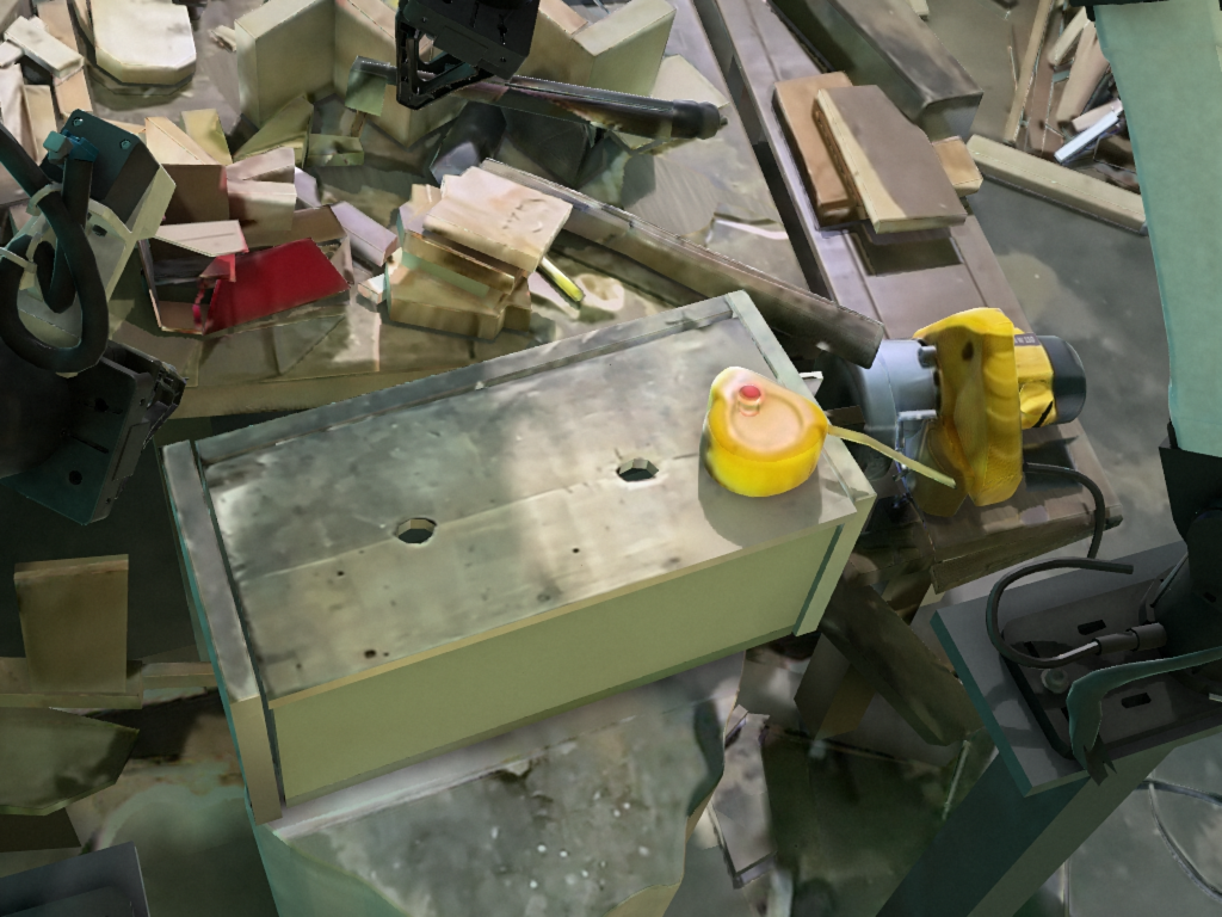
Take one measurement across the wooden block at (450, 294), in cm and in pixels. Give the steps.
Physical size ≈ 9.2 cm
Endpoints: (386, 283), (531, 308)
Size in pixels = √((531 − 386)² + (308 − 283)²) = 147 px
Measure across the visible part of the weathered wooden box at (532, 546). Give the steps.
Physical size ≈ 33.1 cm
Endpoints: (204, 637), (853, 458)
Size in pixels = √((853 − 204)² + (637 − 458)²) = 673 px
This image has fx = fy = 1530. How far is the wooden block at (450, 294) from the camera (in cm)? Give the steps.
Depth = focal length × physical size / size in pixels = 1530 × 9.2 / 147 = 95.8 cm
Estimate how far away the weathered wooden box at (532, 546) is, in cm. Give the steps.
Depth = focal length × physical size / size in pixels = 1530 × 33.1 / 673 = 75.2 cm
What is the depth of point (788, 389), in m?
0.771
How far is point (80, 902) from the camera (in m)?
0.594
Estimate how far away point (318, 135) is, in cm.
103.9
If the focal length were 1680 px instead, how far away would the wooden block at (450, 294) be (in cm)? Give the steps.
Depth = focal length × physical size / size in pixels = 1680 × 9.2 / 147 = 105.1 cm
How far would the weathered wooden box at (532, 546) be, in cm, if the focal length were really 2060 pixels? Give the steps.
Depth = focal length × physical size / size in pixels = 2060 × 33.1 / 673 = 101.3 cm
